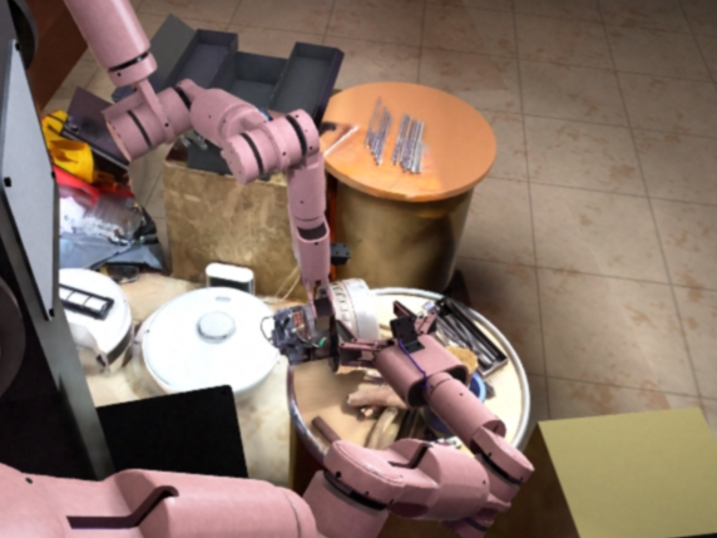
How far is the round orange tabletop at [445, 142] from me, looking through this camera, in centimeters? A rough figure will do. 177
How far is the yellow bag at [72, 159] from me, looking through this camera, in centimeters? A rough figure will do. 201
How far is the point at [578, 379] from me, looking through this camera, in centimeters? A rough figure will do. 196
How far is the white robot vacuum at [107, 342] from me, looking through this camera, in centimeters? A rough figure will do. 181
